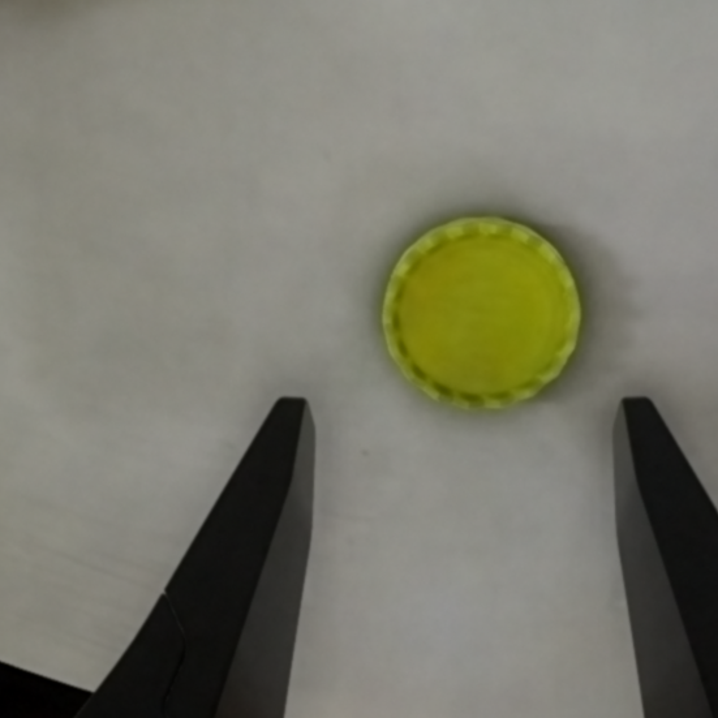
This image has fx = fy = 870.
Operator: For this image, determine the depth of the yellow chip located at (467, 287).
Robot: 5 in
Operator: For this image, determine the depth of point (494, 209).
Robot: 5 in
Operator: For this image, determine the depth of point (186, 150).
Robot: 5 in
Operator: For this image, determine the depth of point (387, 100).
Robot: 5 in
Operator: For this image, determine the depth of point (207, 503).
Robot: 6 in
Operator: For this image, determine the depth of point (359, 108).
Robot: 5 in
